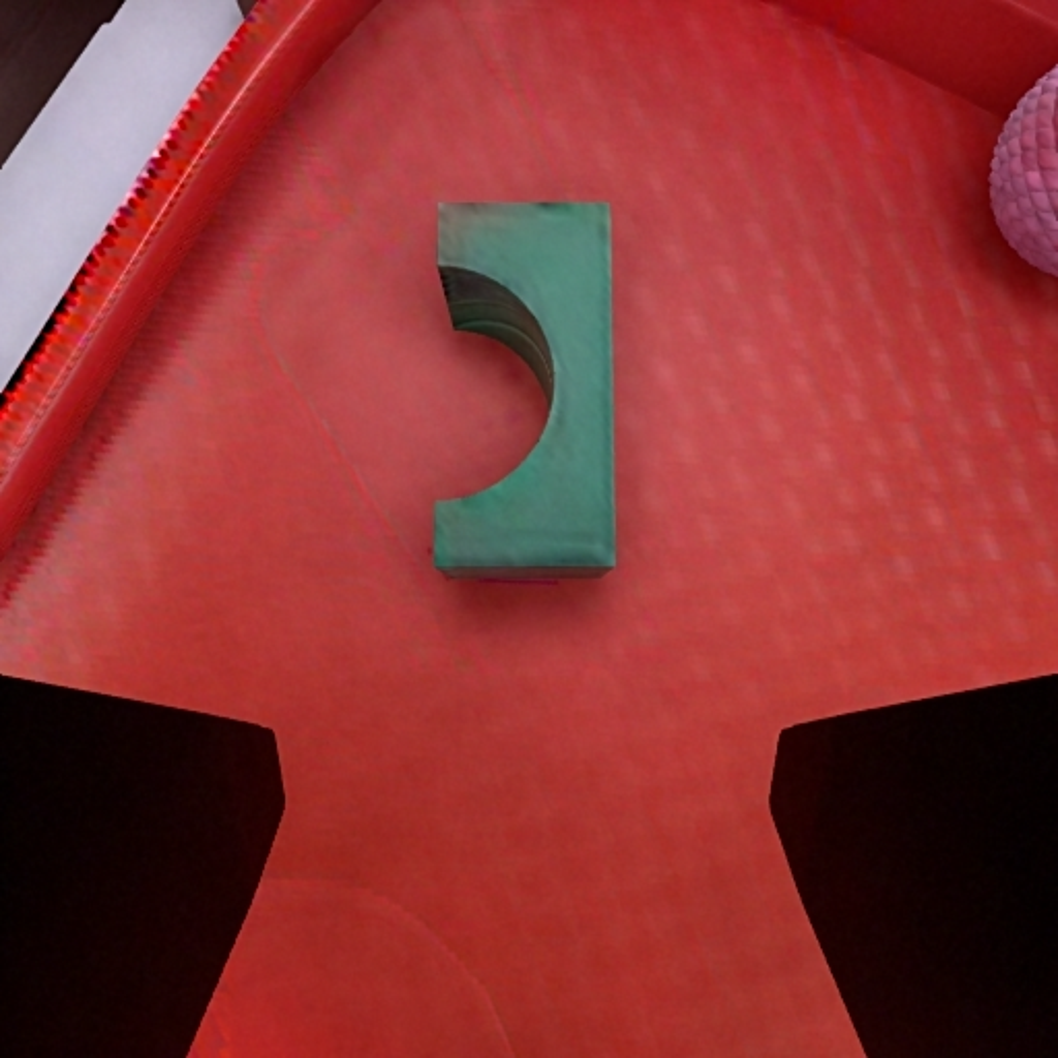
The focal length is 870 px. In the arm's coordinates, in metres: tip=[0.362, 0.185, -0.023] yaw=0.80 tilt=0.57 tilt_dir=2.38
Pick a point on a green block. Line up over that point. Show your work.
Green block: pixel (550, 315)
Going straight down, the gripper lands at: (529, 716)
Error right in the picture: about 0.004 m
Error up in the picture: about 0.065 m
Picture right, in the arm's axes = (cos(yaw), sin(yaw)) = (cos(0.80), sin(0.80)) = (0.697, 0.717)
Picture up, in the arm's axes = (-sin(yaw), cos(yaw)) = (-0.717, 0.697)
Move = error right * picture right + error up * picture up = 0.004 * (0.697, 0.717) + 0.065 * (-0.717, 0.697) = (-0.044, 0.048) m
Goal = tip + move = (0.362, 0.185) + (-0.044, 0.048) = (0.318, 0.233) m
Distance to move = sqrt((-0.044)^2 + 0.048^2) = 0.065 m
Already lined up (within 0.02 m)? 0.065 >= 0.02, so no
